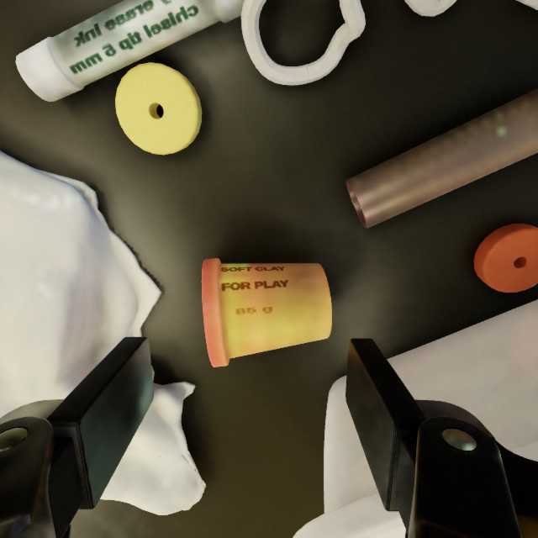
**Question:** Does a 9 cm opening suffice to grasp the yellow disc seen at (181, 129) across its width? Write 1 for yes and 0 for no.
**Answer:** 1

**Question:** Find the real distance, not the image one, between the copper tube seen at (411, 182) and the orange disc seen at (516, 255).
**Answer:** 7.6 cm

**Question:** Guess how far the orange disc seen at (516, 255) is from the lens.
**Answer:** 16.7 cm

